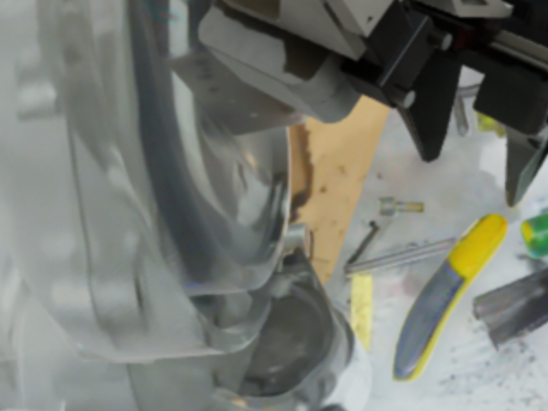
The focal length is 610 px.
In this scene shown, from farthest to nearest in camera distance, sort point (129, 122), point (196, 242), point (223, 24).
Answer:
point (196, 242) > point (129, 122) > point (223, 24)

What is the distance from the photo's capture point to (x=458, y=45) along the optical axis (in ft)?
0.54

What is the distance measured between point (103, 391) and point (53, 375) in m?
0.03

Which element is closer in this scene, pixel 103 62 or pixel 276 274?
pixel 103 62

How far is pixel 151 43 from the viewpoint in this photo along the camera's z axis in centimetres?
22.1

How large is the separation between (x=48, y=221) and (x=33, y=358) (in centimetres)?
13.6

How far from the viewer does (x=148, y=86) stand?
19.3cm

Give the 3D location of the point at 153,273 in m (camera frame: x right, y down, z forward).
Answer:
(-0.040, 0.022, 0.195)

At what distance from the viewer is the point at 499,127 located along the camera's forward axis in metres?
0.39

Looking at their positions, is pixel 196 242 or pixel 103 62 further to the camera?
pixel 196 242

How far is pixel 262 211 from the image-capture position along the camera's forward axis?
32.4 cm

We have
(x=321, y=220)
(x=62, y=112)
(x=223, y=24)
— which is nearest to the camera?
(x=223, y=24)

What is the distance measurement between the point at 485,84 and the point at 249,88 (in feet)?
0.38

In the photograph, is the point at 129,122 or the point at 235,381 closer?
the point at 129,122

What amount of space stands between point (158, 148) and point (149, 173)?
10mm

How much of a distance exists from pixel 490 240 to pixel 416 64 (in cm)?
25.1

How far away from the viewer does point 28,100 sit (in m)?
0.18

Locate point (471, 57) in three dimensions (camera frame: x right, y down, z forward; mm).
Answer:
(56, -42, 162)

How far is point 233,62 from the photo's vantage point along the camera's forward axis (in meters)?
0.15

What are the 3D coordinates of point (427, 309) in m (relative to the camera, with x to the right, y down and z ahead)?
(0.091, 0.063, 0.351)

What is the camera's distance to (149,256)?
192 mm

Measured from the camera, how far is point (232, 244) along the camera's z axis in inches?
10.72
